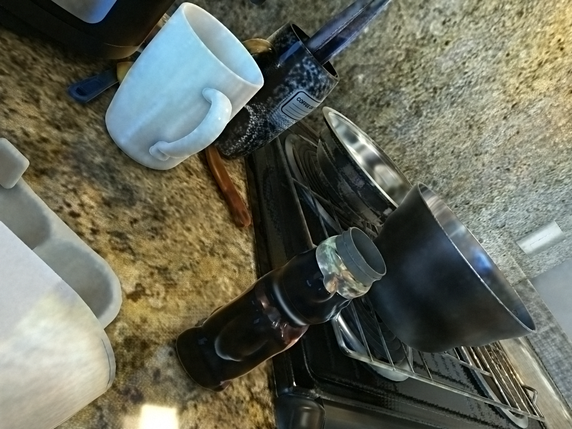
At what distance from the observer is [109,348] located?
9.5 centimetres

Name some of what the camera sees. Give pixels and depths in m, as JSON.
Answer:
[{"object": "wire rack", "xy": [339, 340], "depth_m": 0.378}, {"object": "shallow bowl", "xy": [361, 175], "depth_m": 0.555}, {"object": "blue utensil", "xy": [106, 82], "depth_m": 0.392}, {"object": "white mug", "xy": [161, 107], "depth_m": 0.323}, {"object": "deep pot", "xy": [437, 292], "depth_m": 0.388}, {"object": "wooden turner", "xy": [240, 206], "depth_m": 0.436}]

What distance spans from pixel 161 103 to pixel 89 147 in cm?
7.0

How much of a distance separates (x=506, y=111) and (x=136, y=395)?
902mm

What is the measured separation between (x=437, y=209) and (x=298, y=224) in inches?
7.32

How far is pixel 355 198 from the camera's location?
575 mm

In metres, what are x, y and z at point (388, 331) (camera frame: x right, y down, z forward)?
(0.124, 0.142, 0.495)

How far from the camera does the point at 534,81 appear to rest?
82.4 cm

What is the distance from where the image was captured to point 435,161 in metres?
0.942

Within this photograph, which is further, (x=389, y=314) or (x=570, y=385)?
(x=570, y=385)

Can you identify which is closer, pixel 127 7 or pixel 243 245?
pixel 127 7

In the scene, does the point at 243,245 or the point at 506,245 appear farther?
the point at 506,245

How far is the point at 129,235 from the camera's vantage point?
0.306m

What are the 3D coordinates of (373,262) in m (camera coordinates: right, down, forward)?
(0.054, 0.029, 0.251)

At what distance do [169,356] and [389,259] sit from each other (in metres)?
0.249

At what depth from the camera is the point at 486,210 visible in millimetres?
1103

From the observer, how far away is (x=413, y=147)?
0.900 m

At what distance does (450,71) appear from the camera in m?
0.778
